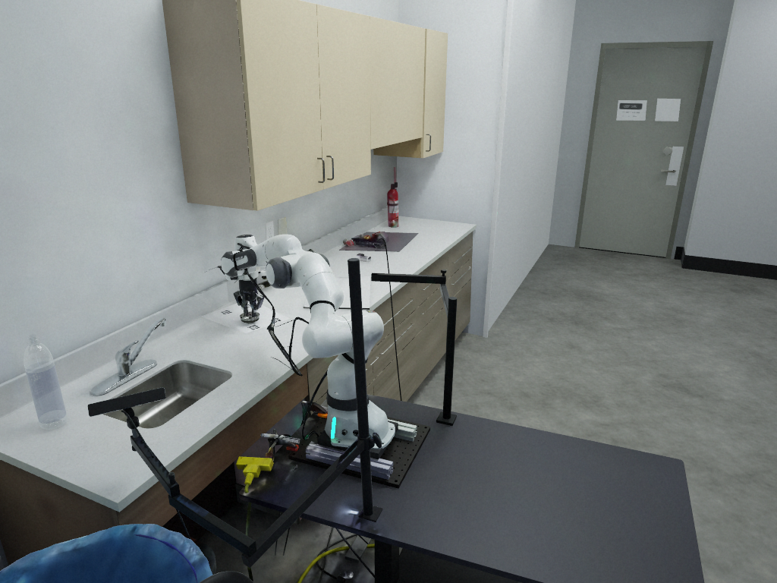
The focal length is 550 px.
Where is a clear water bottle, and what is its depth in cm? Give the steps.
Location: (37, 364)
Edges: (31, 334), (55, 428)
Span in the image = sqrt((55 - 31)**2 + (428 - 334)**2) = 97 px
True span ~ 29.1 cm
Depth = focal length * true span / span in the image = 550 * 29.1 / 97 = 165.0 cm
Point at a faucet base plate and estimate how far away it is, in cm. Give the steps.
Location: (103, 389)
Edges: (91, 394), (153, 359)
Span in the image = sqrt((153 - 91)**2 + (394 - 359)**2) = 71 px
True span ~ 25.0 cm
Depth = focal length * true span / span in the image = 550 * 25.0 / 71 = 193.7 cm
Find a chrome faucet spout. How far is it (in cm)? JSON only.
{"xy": [124, 369], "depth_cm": 188.2}
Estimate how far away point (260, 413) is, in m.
1.887
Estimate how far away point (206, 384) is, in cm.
204.8
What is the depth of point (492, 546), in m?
1.409
